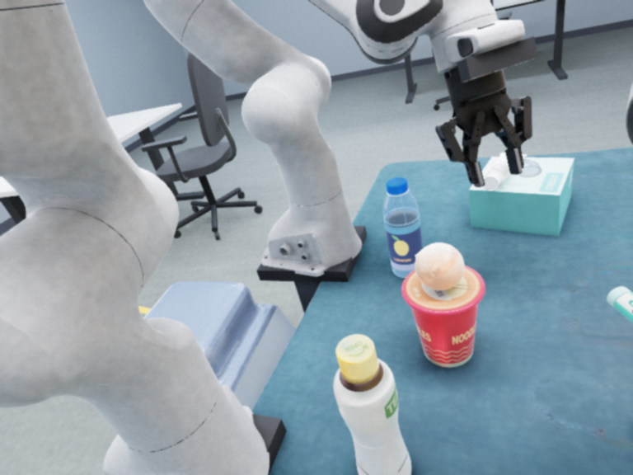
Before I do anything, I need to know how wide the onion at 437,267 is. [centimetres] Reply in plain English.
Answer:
6.2 cm wide.
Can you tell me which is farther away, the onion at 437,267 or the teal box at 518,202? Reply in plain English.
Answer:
The teal box is deeper.
